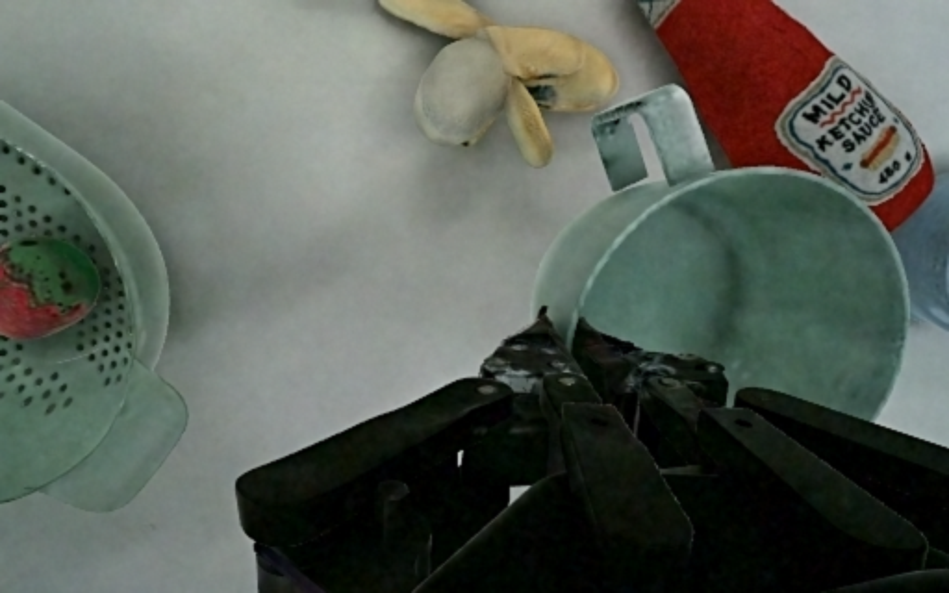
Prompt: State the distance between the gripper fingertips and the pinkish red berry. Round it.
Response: 0.26 meters

